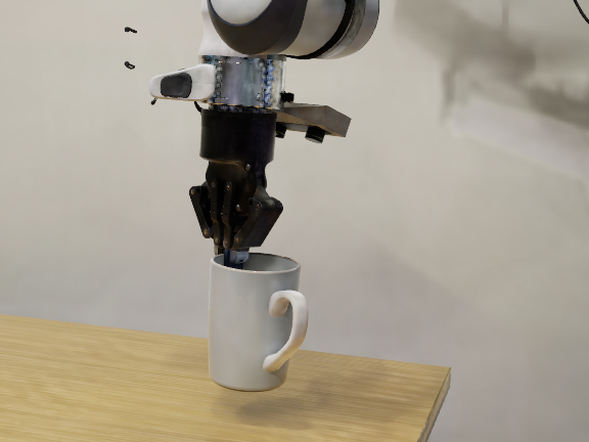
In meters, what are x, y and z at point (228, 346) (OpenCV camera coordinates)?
(-0.063, 0.120, 0.905)

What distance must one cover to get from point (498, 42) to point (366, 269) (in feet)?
1.174

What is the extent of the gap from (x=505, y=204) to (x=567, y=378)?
0.250 m

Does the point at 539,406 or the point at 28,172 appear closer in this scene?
the point at 539,406

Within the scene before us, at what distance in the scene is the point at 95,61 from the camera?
1.395 metres

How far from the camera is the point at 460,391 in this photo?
1.305 metres

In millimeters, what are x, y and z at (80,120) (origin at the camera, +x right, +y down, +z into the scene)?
(-320, -151, 1414)

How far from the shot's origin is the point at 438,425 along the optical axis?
4.332 ft

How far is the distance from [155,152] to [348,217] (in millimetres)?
302

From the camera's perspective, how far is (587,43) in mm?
1200

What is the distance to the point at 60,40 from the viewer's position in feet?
4.614

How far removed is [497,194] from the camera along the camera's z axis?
49.46 inches

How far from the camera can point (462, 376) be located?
1301 millimetres

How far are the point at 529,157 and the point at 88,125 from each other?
0.645 meters

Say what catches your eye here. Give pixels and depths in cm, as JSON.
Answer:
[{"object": "white mug", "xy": [244, 307], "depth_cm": 89.2}]

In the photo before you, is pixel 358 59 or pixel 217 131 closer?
pixel 217 131

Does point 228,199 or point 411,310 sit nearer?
point 228,199

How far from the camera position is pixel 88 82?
4.602ft
